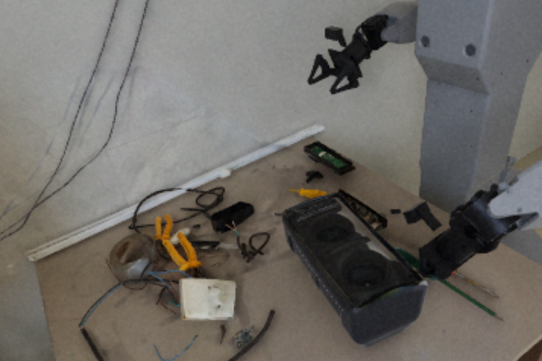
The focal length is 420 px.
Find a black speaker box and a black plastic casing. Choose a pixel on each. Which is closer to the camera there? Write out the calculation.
Black speaker box: pixel (406, 304), depth ≈ 68.0 cm
Black plastic casing: pixel (245, 210), depth ≈ 104.6 cm
Comparison: 68.0 < 104.6
Answer: black speaker box
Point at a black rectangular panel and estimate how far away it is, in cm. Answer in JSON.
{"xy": [339, 240], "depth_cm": 76.4}
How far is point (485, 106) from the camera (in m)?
0.983
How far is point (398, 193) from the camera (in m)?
1.083
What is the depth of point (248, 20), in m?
1.113
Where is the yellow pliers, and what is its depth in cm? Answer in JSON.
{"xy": [193, 263], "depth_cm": 90.7}
